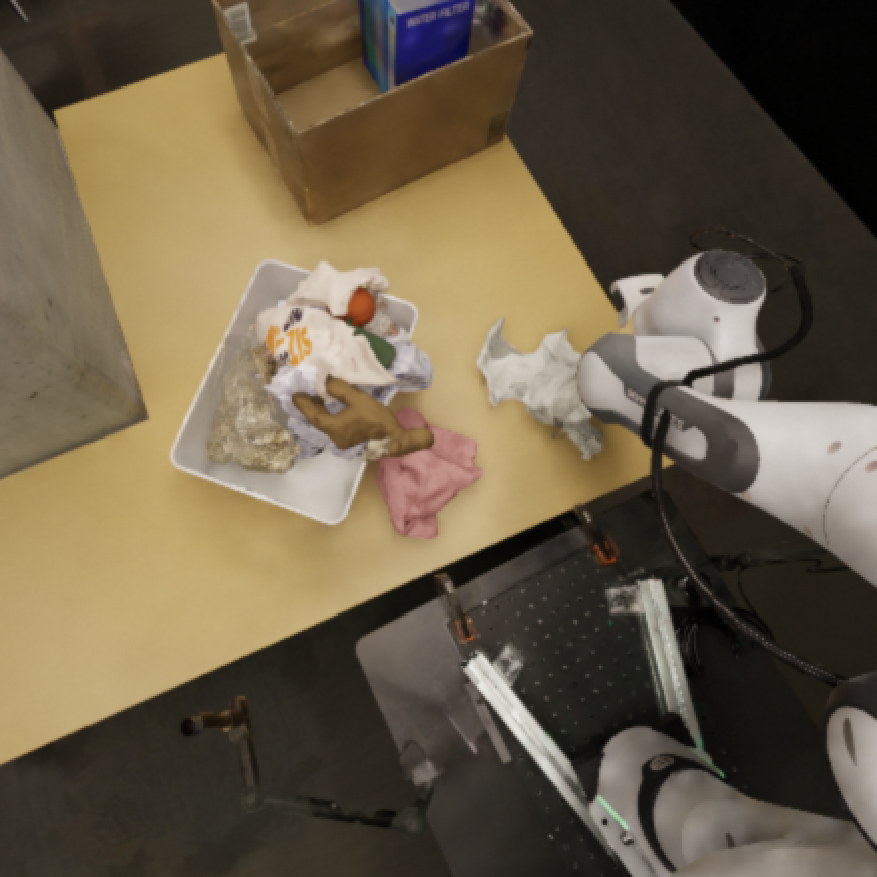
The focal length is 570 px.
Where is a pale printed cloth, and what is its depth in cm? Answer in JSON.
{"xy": [355, 361], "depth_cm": 87.8}
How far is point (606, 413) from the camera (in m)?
0.595
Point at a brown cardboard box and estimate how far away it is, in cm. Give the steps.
Position in the image: (371, 137)
Edge pixels: (247, 118), (508, 1)
Span in the image = sqrt((508 - 247)**2 + (118 - 1)**2) = 286 px
Physical span ~ 53.4 cm
Distance from the camera = focal length * physical span / span in the image = 570 * 53.4 / 286 = 106.4 cm
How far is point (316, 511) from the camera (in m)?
1.004
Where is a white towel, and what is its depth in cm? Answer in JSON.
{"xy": [548, 391], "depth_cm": 98.9}
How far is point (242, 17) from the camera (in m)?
1.099
